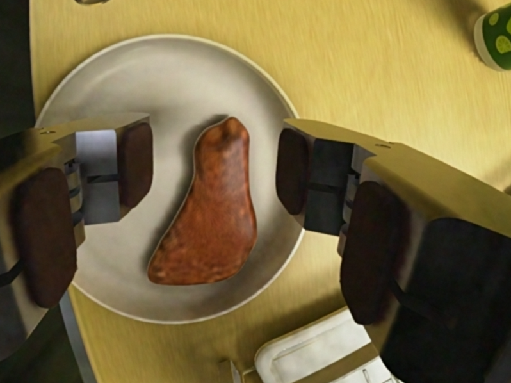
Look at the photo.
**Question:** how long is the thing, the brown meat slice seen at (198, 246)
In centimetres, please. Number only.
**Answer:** 12.4

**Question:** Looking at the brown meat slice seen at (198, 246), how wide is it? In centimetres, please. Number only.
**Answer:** 5.6

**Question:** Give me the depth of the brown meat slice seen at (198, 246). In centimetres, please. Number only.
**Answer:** 25.0

